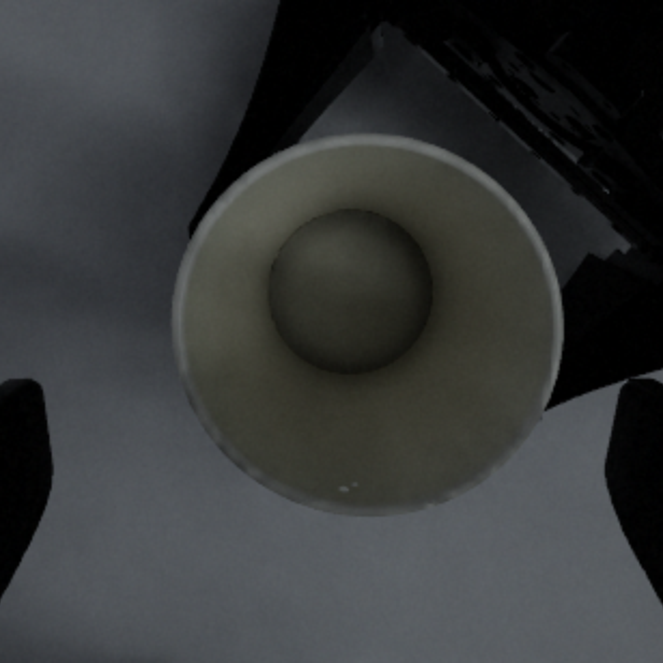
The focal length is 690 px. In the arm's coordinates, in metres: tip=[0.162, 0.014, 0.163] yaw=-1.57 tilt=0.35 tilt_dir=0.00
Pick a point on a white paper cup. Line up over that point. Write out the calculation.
White paper cup: at (367, 384)
Spot straight below the gripper: (325, 333)
Offset right in the image: about 0.012 m
Offset up in the image: about -0.013 m
Image right, in the arm's axes = (cos(yaw), sin(yaw)) = (cos(-1.57), sin(-1.57)) = (0.001, -1.000)
Image up, in the arm's axes = (-sin(yaw), cos(yaw)) = (1.000, 0.001)
Move = offset right * image right + offset up * image up = 0.012 * (0.001, -1.000) + (-0.013) * (1.000, 0.001) = (-0.013, -0.012) m
Target = tip + move = (0.162, 0.014) + (-0.013, -0.012) = (0.149, 0.002) m
Distance to move = sqrt((-0.013)^2 + (-0.012)^2) = 0.018 m
Lined up before moving (within 0.02 m)? 0.018 < 0.02, so yes
